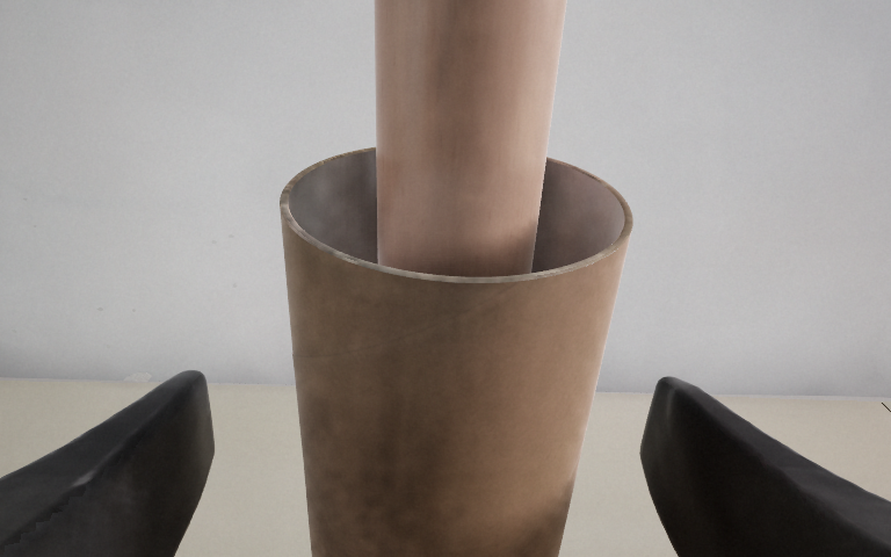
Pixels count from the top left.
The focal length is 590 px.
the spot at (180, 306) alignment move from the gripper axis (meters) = 0.178 left, then 0.105 down
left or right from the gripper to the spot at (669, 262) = right
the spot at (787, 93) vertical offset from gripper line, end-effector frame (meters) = 0.042 up
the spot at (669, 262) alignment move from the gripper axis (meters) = 0.166 right, then 0.071 down
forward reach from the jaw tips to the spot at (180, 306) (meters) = 0.285
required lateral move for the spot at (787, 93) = right
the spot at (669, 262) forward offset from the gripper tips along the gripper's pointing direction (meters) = 0.275
